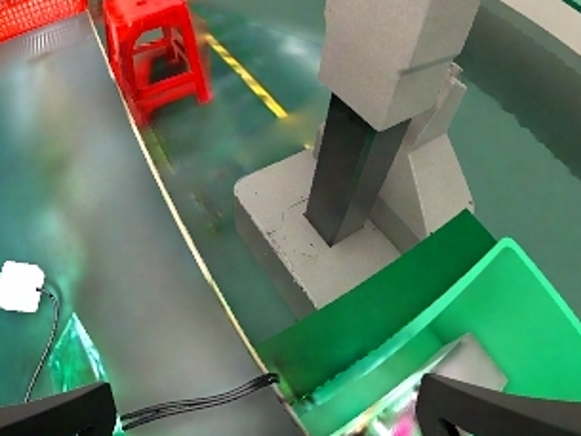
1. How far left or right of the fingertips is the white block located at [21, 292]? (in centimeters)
left: 20.3 centimeters
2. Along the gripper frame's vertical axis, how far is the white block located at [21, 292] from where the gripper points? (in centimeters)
down: 4.0 centimeters
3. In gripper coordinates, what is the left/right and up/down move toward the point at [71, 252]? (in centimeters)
left: 17.9 centimeters and down: 1.7 centimeters
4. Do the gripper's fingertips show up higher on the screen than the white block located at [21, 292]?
no
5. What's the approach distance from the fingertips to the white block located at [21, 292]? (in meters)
0.147 meters
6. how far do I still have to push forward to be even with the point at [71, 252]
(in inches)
7.9 inches
